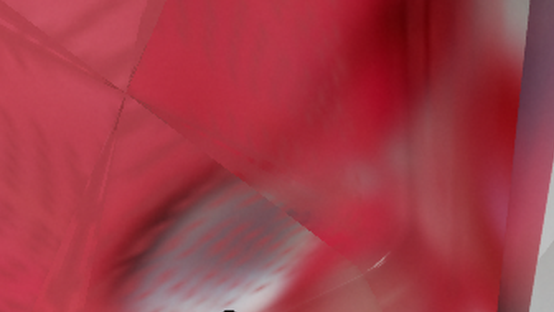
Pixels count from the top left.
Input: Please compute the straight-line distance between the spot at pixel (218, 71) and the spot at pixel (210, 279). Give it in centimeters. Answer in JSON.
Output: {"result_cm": 9.9}
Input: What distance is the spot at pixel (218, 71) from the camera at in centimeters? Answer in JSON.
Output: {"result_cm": 22.0}
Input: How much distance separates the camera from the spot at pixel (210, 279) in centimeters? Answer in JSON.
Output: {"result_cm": 28.2}
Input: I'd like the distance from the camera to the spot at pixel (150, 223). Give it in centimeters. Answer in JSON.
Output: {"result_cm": 24.8}
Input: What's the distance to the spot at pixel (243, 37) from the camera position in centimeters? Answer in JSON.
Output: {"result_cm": 21.6}
